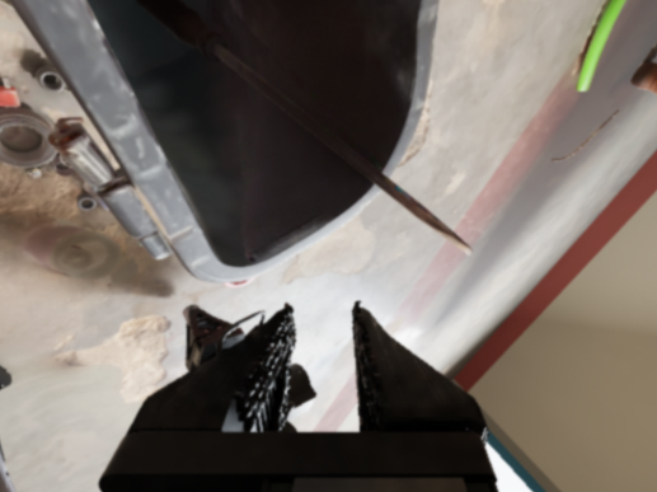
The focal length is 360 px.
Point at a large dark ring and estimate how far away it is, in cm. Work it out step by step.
Location: (23, 115)
Edges: (18, 107), (18, 167)
Size in pixels = 167 - 107 = 60 px
Actual size: about 5.7 cm
Depth = focal length * actual size / size in pixels = 360 * 5.7 / 60 = 34.2 cm
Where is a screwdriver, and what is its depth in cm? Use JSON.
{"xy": [181, 17], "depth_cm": 30.1}
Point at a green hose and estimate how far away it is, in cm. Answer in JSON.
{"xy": [610, 8], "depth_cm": 82.5}
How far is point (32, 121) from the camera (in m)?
0.336
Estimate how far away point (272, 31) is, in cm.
31.3
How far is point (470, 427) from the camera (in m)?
0.072
